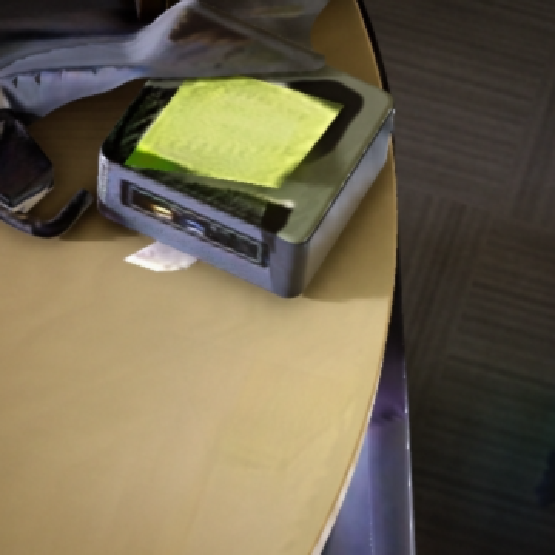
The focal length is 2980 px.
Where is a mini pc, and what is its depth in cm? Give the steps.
Location: (235, 185)
Edge pixels: (132, 102), (357, 205)
Apparent size = √((357 − 132)² + (205 − 102)²) = 247 px
Physical size ≈ 12.4 cm
Depth = focal length × physical size / apparent size = 2980 × 12.4 / 247 = 149.6 cm
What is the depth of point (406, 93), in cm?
253.4
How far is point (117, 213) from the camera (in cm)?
149.3
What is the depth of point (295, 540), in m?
1.403
